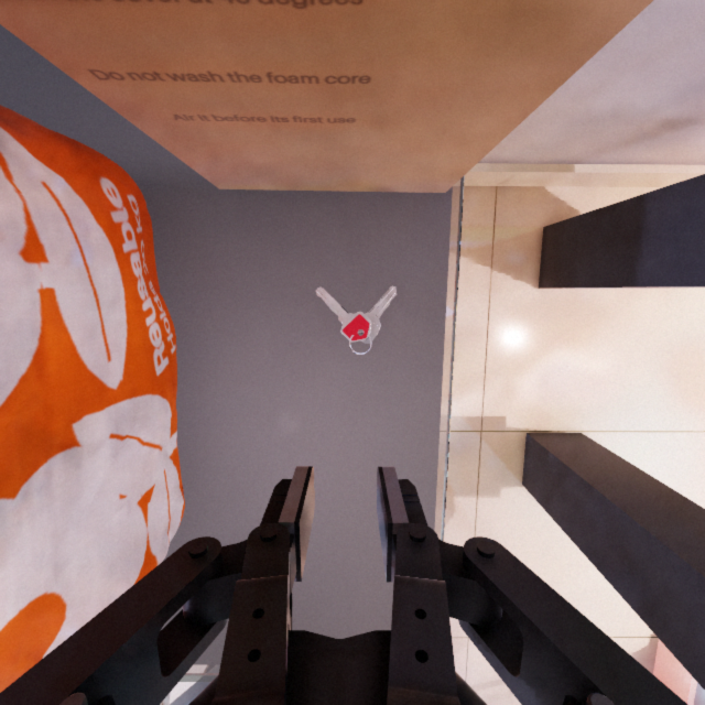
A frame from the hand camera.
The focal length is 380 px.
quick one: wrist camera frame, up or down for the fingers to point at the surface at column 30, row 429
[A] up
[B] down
A
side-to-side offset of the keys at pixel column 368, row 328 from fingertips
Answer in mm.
right 15 mm
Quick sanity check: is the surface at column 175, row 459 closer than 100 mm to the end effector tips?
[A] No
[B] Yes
A
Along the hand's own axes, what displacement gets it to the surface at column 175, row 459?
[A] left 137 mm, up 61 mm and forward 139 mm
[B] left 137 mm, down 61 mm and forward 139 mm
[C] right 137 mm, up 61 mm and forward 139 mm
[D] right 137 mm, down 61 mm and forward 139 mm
B
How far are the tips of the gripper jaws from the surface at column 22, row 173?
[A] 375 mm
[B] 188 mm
B
